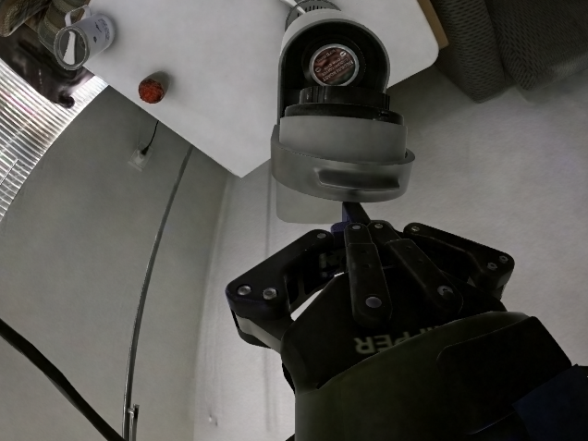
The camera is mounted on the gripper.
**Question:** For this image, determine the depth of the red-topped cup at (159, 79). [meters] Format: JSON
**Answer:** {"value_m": 0.406}

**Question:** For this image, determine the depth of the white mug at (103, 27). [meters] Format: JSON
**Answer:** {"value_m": 0.292}

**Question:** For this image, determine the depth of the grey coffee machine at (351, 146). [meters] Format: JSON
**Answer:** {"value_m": 0.146}

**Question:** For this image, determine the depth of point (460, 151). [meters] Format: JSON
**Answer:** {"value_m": 0.527}

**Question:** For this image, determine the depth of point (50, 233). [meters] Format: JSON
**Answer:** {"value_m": 0.504}

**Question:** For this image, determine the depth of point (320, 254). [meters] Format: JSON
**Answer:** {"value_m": 0.117}

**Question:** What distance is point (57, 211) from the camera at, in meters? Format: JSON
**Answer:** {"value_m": 0.542}

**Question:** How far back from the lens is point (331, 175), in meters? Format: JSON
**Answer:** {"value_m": 0.147}

